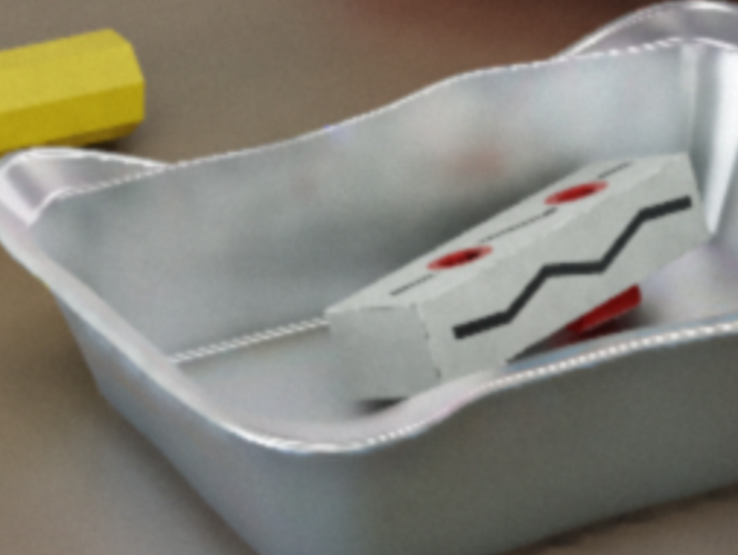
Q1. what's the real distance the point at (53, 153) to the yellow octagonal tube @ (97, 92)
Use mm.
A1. roughly 110 mm

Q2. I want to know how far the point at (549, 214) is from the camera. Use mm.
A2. It's 922 mm away.

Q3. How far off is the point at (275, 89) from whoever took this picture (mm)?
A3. The depth is 1056 mm.

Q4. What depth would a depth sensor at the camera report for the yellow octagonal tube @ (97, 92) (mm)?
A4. 1005 mm.

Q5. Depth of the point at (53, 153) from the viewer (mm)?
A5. Estimated at 897 mm.

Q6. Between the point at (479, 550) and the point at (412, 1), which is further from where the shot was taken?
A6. Looks like the point at (412, 1).

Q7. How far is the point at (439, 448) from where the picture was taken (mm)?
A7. I'd estimate 814 mm.

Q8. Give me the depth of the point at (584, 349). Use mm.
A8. About 825 mm from the camera.

